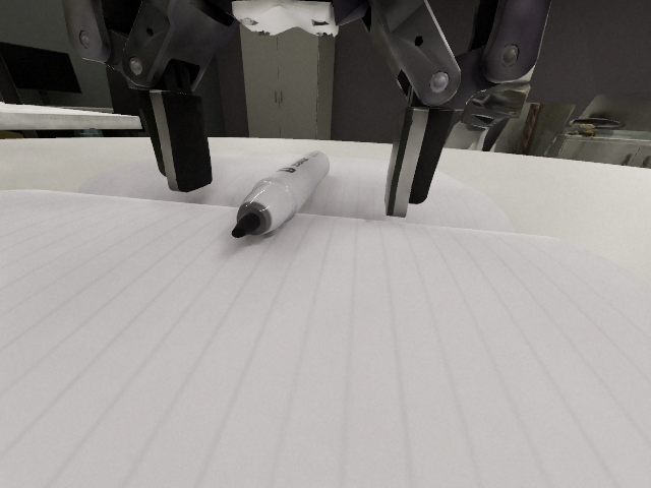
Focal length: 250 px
depth to the white marker located at x=260, y=212 (millimetres) = 64
the spot at x=370, y=249 camera distance (millimetres) = 71
estimated depth of the spot at x=458, y=58 (millimetres) = 74
camera depth of the spot at x=472, y=45 (millimetres) = 84
the spot at x=526, y=273 distance from viewpoint (millimetres) = 63
nearer of the spot at x=265, y=11 and the spot at x=210, y=482 = spot at x=210, y=482
the spot at x=244, y=342 distance to camera (millimetres) = 43
